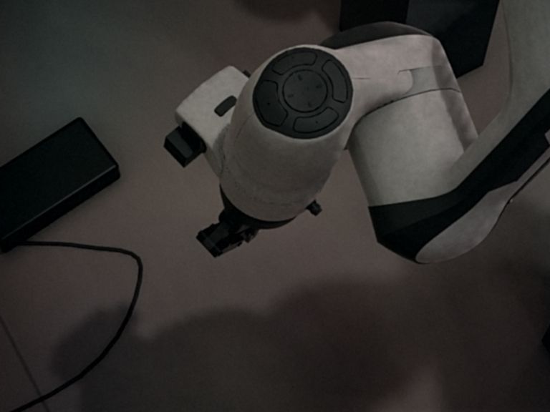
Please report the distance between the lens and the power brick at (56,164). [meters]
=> 2.00m.
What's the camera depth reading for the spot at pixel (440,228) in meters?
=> 1.15m.
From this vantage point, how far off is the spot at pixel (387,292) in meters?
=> 1.97m.
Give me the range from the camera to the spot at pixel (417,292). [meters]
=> 1.97m.
